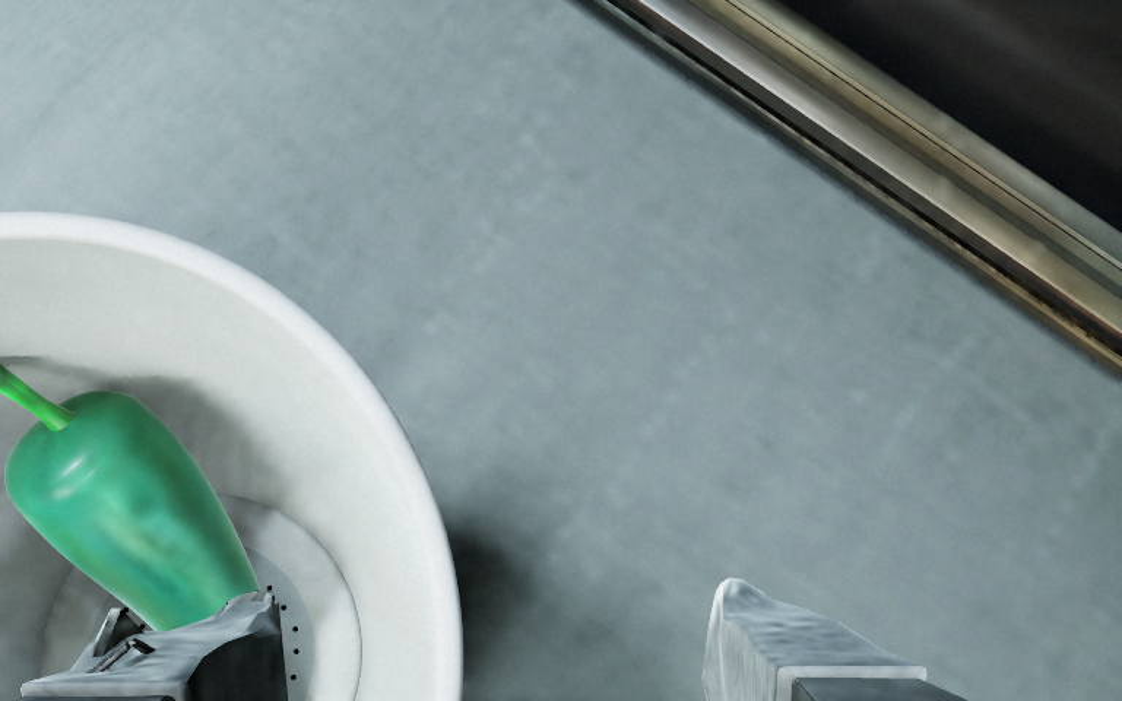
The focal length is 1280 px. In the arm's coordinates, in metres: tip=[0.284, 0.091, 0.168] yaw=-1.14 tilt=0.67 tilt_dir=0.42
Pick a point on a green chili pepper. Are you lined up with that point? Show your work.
Green chili pepper: at (79, 487)
Where the gripper would land if lowered straight down: (522, 622)
Offset right in the picture ≈ -0.075 m
Offset up in the picture ≈ 0.023 m
Picture right, in the arm's axes = (cos(yaw), sin(yaw)) = (cos(-1.14), sin(-1.14)) = (0.418, -0.909)
Picture up, in the arm's axes = (-sin(yaw), cos(yaw)) = (0.909, 0.418)
Move = offset right · picture right + offset up · picture up = -0.075 · (0.418, -0.909) + 0.023 · (0.909, 0.418) = (-0.010, 0.078) m
Target = tip + move = (0.284, 0.091) + (-0.010, 0.078) = (0.274, 0.169) m
Distance to move = √((-0.010)² + 0.078²) = 0.079 m
Lined up (within 0.02 m)? 0.079 ≥ 0.02, so no
